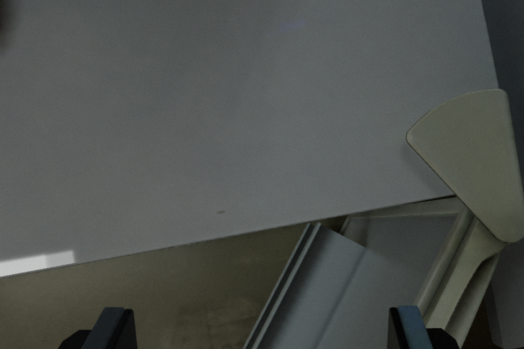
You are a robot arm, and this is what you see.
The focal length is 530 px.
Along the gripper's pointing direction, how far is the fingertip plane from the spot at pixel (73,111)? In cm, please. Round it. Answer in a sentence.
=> Ignoring sideways offset, the spot at pixel (73,111) is ahead of the fingertips along the gripper's axis by 26 cm.
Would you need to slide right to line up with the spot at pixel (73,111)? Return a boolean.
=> False
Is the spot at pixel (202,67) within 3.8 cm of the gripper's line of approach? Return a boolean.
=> False
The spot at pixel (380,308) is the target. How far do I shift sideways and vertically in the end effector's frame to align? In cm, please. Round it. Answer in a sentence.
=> Move the gripper 9 cm to the right and 20 cm down.
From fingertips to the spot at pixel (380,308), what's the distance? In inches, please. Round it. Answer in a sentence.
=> The spot at pixel (380,308) is located 16 in from the end effector's fingertips.
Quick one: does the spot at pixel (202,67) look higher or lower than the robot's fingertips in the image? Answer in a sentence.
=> The spot at pixel (202,67) is higher in the image.
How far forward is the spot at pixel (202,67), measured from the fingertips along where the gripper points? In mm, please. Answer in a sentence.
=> Only counting the approach direction, the spot at pixel (202,67) is forward of the fingertip plane by 271 mm.
